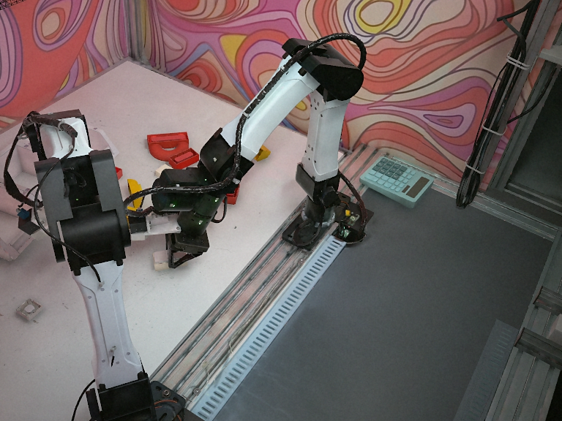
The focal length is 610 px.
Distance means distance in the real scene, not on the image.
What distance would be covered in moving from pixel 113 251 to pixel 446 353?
0.668 m

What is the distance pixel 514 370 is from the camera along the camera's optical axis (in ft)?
3.650

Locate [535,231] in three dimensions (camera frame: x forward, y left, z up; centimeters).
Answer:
(137.6, -57.8, -4.7)

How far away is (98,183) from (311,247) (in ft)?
1.981

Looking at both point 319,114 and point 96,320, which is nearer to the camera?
point 96,320

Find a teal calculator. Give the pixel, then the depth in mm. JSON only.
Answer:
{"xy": [401, 180], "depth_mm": 1427}

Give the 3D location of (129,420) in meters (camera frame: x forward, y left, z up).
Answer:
(0.871, 0.219, -0.303)

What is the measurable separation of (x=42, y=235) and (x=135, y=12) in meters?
0.886

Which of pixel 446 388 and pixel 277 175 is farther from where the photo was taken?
pixel 277 175

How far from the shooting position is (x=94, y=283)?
29.68 inches

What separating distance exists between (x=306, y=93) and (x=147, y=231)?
380mm

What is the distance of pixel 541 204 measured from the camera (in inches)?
57.02

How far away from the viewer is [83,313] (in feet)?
3.592

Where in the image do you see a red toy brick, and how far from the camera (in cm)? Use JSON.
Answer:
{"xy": [178, 158], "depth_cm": 139.6}

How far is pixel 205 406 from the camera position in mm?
990

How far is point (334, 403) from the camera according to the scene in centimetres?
102.2

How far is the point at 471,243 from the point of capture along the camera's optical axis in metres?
1.329

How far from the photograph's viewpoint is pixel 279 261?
1.236 m

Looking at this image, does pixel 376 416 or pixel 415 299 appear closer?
pixel 376 416
